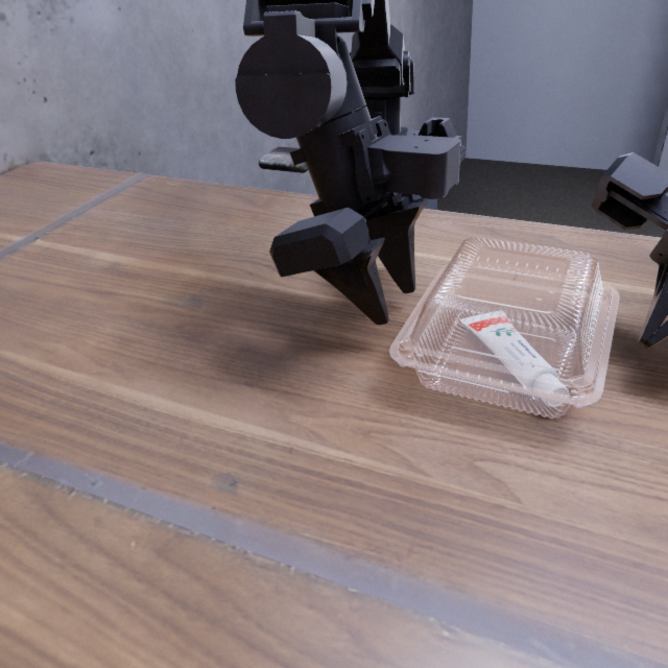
**Guess how far the surface at (311, 403) is from the lens.
A: 21.0 centimetres B: 44.2 centimetres**
B: 44.2 centimetres

**Guess how far the clear clamshell container at pixel (483, 312) is from the lens.
A: 21.1 centimetres B: 39.3 centimetres**
B: 39.3 centimetres

**Guess how far the surface at (161, 516) is from the lens.
A: 36.7 centimetres B: 137.0 centimetres C: 56.9 centimetres D: 88.3 centimetres**
A: 36.7 centimetres

**Guess how far the surface at (213, 71) is from the lens.
A: 128.5 centimetres B: 256.9 centimetres C: 64.2 centimetres**
A: 128.5 centimetres

**Guess how far the surface at (455, 595) is from the lens.
A: 106.5 centimetres B: 57.7 centimetres C: 196.5 centimetres D: 31.3 centimetres**
D: 31.3 centimetres

**Guess how far the surface at (114, 68) is from the lens.
A: 72.0 centimetres B: 104.8 centimetres C: 49.4 centimetres**
B: 104.8 centimetres

**Has the surface at (228, 523) got more than 20 centimetres of space between it and the camera?
A: No B: Yes**
B: Yes

